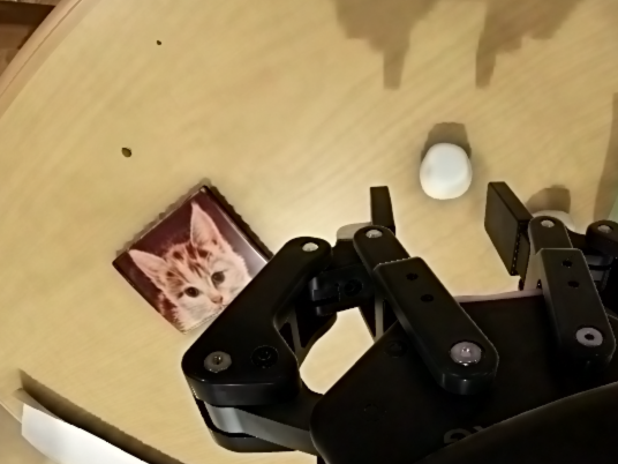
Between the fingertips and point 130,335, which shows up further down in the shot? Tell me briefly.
Point 130,335 is further down in the shot.
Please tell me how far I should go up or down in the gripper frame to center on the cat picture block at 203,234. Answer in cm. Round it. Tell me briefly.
The gripper should go 5 centimeters down.
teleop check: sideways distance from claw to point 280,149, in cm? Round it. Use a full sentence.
To line the gripper up with point 280,149, it needs to move 8 centimeters to the left.
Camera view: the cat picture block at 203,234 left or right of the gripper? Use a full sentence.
The cat picture block at 203,234 is positioned to the gripper's left.
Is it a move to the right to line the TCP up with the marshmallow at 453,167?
Yes.
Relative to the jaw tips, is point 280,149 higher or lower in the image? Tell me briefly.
Point 280,149 is higher in the image.
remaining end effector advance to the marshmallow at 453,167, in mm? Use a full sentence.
In the gripper's forward direction, the gap from the tips to the marshmallow at 453,167 measures 47 millimeters.
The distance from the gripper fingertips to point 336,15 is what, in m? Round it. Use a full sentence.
The Euclidean distance from the gripper fingertips to point 336,15 is 0.11 meters.
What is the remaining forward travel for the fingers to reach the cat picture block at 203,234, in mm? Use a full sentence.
The axial distance from the jaws to the cat picture block at 203,234 is 61 millimeters.
